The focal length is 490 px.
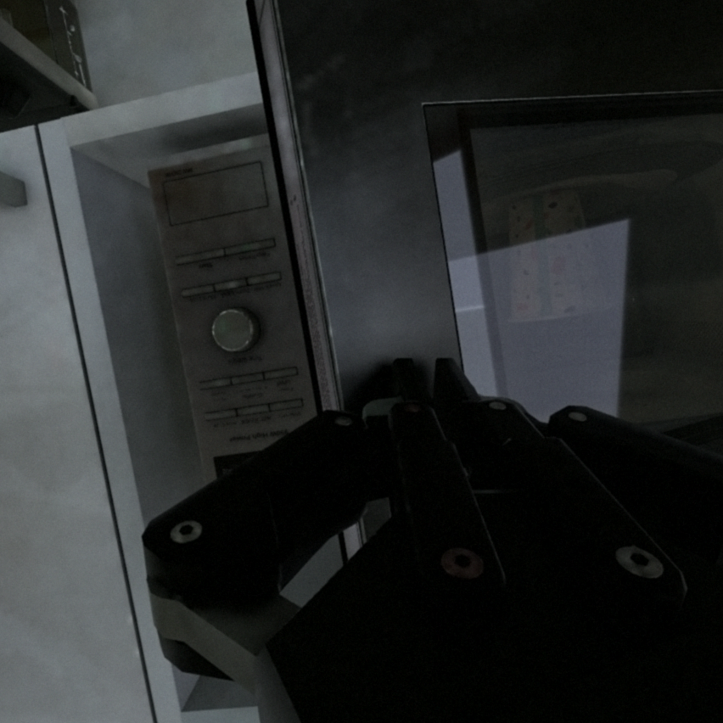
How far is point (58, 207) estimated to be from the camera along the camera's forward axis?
0.302 metres

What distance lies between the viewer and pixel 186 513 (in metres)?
0.086

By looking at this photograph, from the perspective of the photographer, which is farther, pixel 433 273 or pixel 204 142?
pixel 204 142

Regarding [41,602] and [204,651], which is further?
[41,602]

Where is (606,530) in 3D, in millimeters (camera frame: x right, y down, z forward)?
(38, 26, 78)

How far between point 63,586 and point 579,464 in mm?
364

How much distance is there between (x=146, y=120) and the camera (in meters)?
0.293

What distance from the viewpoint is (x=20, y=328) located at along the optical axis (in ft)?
1.020

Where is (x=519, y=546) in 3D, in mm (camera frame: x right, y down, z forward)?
(26, 31, 84)

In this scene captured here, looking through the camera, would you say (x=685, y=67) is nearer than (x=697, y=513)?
No

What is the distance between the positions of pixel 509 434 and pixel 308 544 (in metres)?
0.052

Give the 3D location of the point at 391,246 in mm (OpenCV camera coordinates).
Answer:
(10, -41, 174)

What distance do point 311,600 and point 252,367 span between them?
0.257 metres

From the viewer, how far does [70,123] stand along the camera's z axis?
0.296 m

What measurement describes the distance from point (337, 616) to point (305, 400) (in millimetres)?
252

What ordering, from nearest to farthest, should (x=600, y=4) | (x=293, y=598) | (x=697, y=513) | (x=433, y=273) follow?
(x=697, y=513)
(x=433, y=273)
(x=600, y=4)
(x=293, y=598)

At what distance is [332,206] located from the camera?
6.55 inches

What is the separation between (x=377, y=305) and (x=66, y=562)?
301mm

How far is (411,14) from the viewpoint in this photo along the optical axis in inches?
6.83

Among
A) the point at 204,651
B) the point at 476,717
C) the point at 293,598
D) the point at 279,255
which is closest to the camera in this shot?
the point at 476,717

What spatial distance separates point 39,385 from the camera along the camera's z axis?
314 mm

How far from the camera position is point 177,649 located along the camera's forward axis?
84 mm

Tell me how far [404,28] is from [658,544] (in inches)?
6.98
